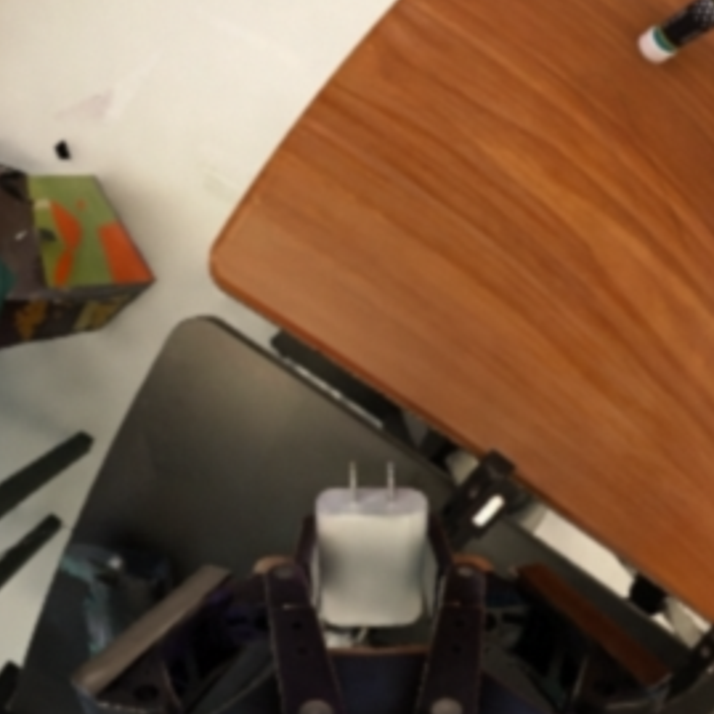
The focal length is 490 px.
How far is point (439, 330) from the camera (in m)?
0.23
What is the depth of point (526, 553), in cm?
28.5
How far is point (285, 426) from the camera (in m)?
0.26
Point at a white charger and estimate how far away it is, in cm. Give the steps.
Position in the image: (364, 521)
Endpoints: (319, 542), (424, 542)
Size in pixels = 424 - 319 = 105 px
Real size ≈ 3.6 cm
Depth = focal length · real size / size in pixels = 490 · 3.6 / 105 = 16.8 cm
